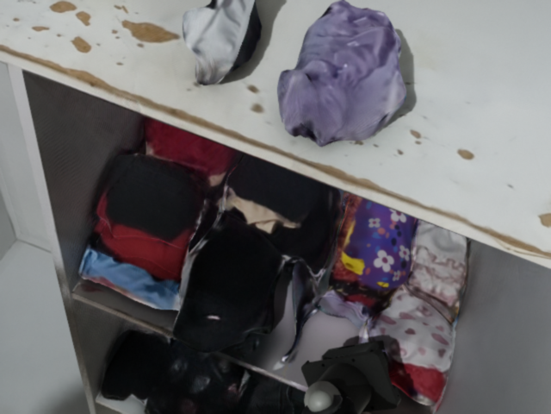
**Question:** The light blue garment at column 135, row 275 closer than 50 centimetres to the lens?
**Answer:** No

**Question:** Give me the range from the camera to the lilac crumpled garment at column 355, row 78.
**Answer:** 48.2 centimetres

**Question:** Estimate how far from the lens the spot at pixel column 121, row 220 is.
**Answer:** 73.4 centimetres

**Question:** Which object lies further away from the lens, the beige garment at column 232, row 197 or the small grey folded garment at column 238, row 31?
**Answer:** The beige garment

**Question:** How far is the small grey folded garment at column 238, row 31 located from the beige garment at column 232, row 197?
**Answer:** 37.0 centimetres

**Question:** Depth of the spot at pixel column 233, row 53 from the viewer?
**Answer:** 47.2 centimetres

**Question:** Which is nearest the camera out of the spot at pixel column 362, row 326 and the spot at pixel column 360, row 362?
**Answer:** The spot at pixel column 360, row 362

